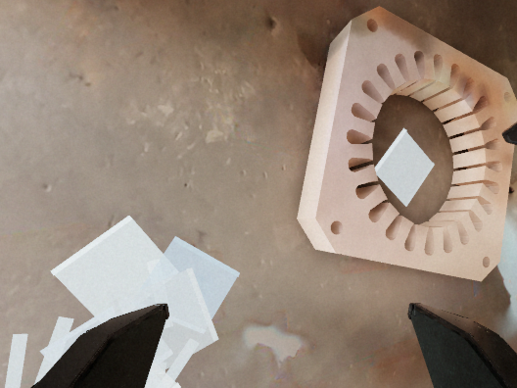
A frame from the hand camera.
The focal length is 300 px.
[INFO] the insulator sheet at pixel (415, 167) left or right of hand: Right
[INFO] wrist cam up-down from the tool axis to the insulator sheet at pixel (415, 167): 1.1 in up
[INFO] fingertips to the empty stator core at pixel (360, 65): 1.4 in right / 3.3 in up / 3.2 in forward
[INFO] Vertical TCP aim correction toward the spot at pixel (436, 43) (wrist cam): Up
[INFO] sideways move to the spot at pixel (436, 43): 3.3 in right
[INFO] axial distance tip to the insulator sheet at pixel (415, 167): 4.0 in
[INFO] gripper tip distance to the spot at pixel (321, 91): 4.7 in
